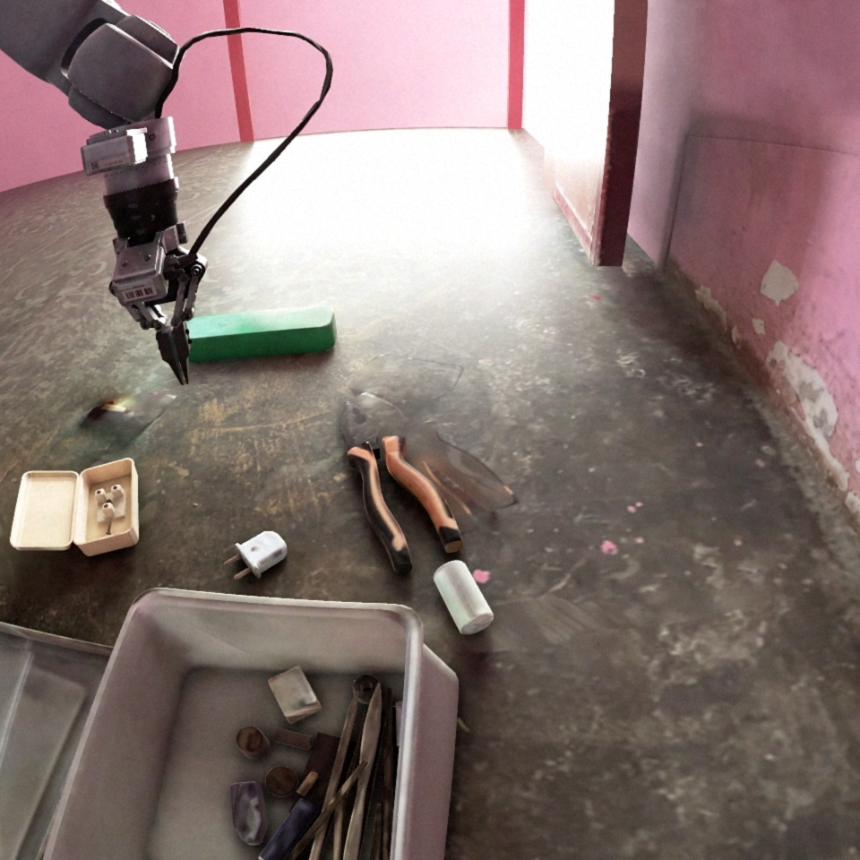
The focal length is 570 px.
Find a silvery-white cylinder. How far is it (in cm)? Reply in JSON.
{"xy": [463, 603], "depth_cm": 39.2}
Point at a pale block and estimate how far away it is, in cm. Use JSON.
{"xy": [296, 701], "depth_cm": 34.2}
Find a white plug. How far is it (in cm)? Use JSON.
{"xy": [264, 551], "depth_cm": 44.9}
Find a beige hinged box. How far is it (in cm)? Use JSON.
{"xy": [48, 521], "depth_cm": 45.3}
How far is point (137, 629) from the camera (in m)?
0.32
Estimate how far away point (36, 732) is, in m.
0.33
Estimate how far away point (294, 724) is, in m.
0.35
